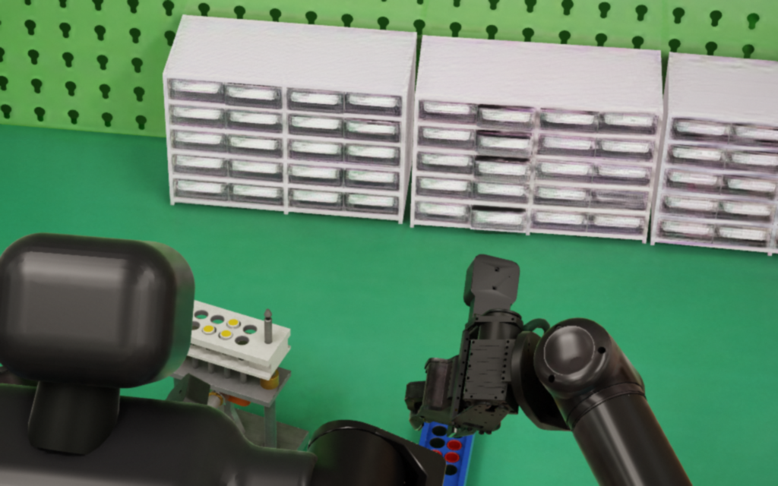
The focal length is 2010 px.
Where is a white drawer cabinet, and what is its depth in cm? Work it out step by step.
Location: (349, 135)
Edges: (280, 211), (294, 23)
Apparent size = √((294 − 280)² + (211 − 23)²) = 189 px
Actual size ≈ 26.0 cm
Depth = focal length × actual size / apparent size = 2010 × 26.0 / 189 = 276.5 cm
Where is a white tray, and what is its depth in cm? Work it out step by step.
Location: (254, 362)
Edges: (229, 368), (245, 315)
Apparent size = √((245 − 229)² + (368 − 315)²) = 55 px
Actual size ≈ 6.7 cm
Depth = focal length × actual size / apparent size = 2010 × 6.7 / 55 = 244.9 cm
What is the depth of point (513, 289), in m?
1.999
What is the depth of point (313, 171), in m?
2.749
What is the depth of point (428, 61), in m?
2.713
